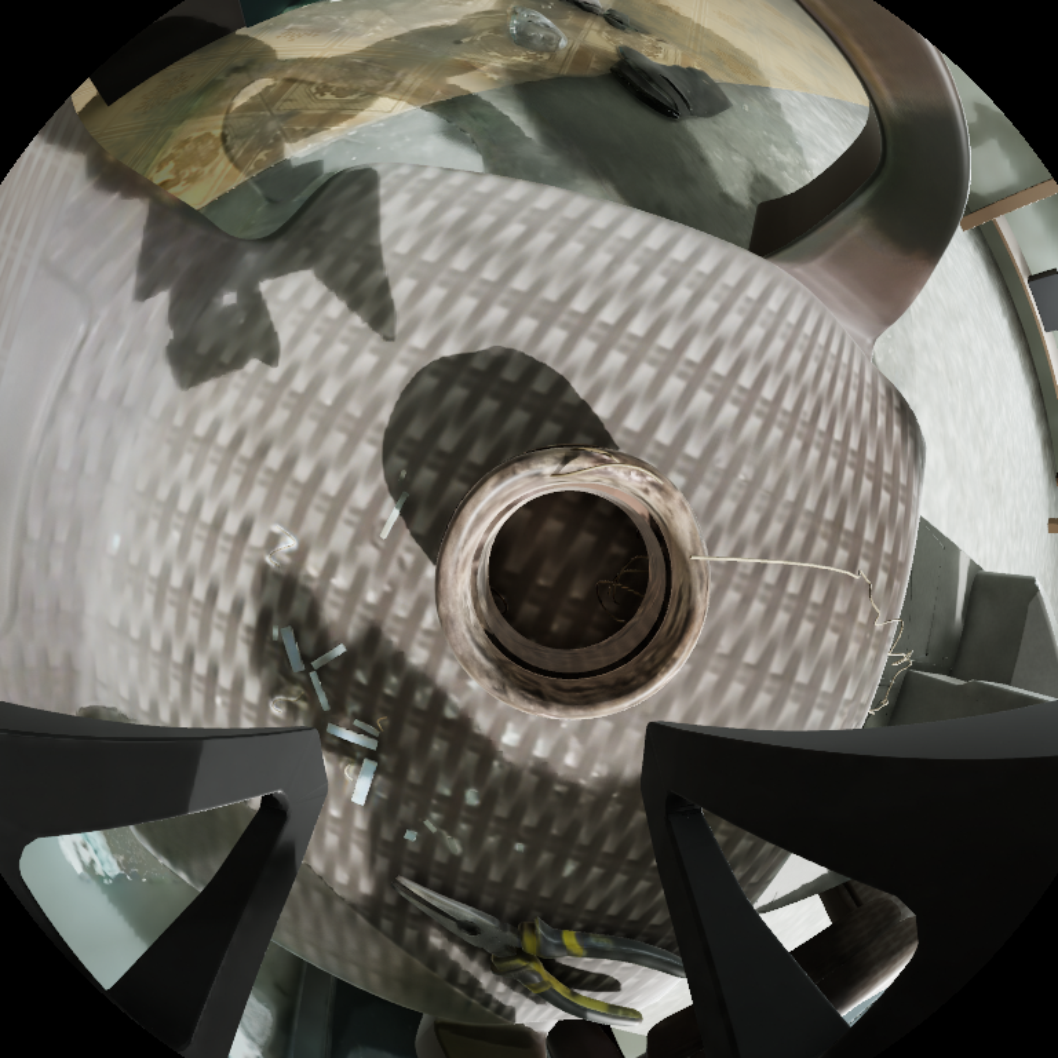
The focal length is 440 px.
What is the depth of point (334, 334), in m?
0.19
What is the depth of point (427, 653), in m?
0.20
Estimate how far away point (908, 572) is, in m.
0.19
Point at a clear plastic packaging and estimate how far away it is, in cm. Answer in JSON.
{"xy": [529, 39], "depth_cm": 45.8}
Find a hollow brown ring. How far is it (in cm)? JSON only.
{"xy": [498, 646], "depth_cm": 16.0}
